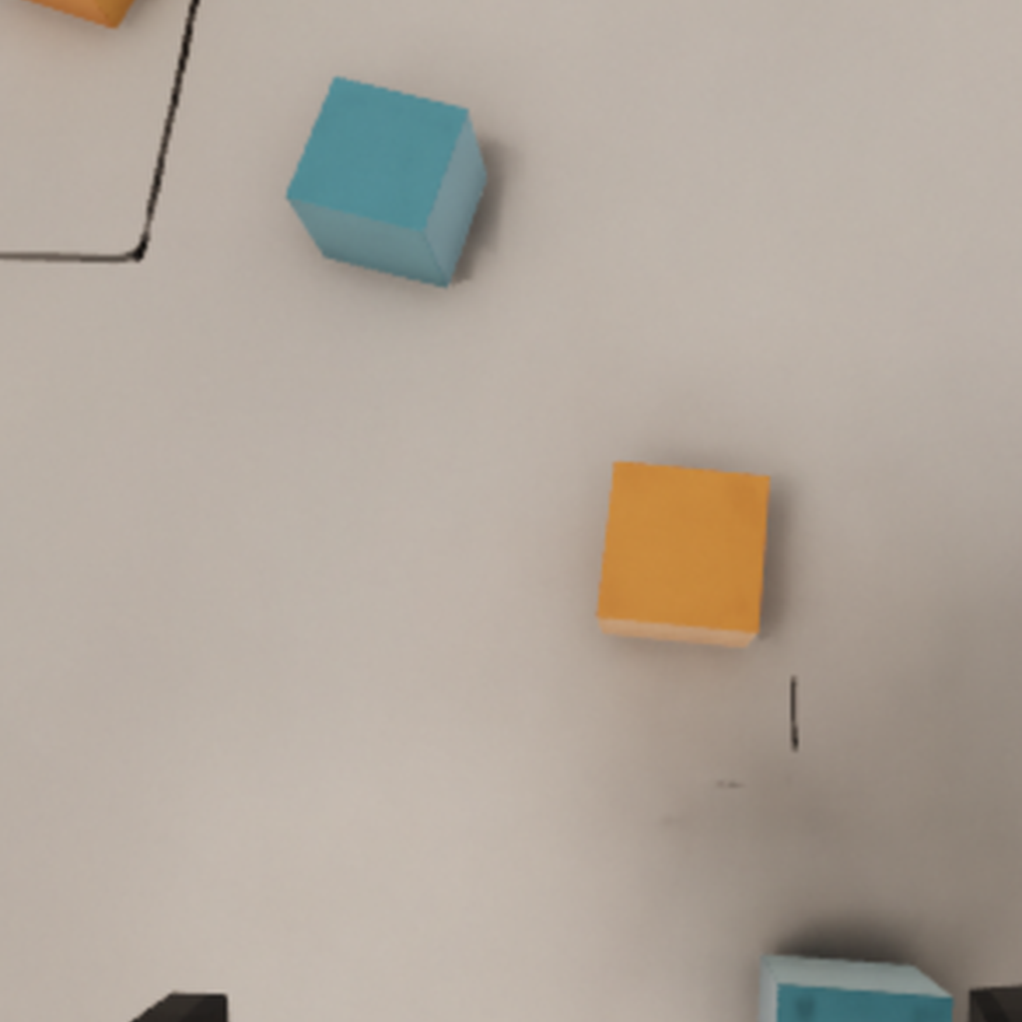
[request] I'd like to know the width of the orange block seen at (656, 572).
(A) 9.2 inches
(B) 2.8 inches
(C) 1.6 inches
(D) 5.1 inches
[reply] C
